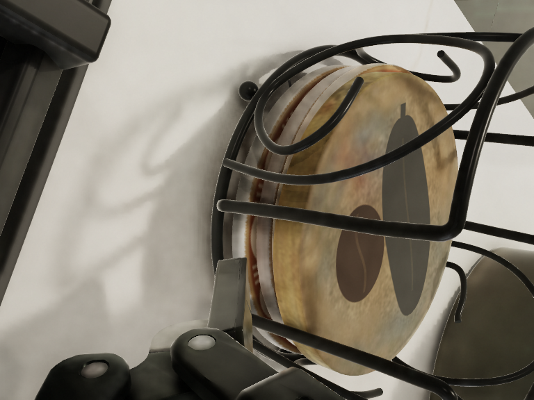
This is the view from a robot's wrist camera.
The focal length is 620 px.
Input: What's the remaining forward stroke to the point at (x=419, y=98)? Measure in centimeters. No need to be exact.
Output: 5
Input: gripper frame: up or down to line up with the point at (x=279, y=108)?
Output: up
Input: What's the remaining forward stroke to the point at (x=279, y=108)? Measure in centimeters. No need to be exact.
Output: 3
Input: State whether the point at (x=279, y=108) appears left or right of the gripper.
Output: left
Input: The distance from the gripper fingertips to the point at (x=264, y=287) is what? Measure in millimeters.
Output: 38
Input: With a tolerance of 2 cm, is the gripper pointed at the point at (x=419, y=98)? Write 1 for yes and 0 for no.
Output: 0
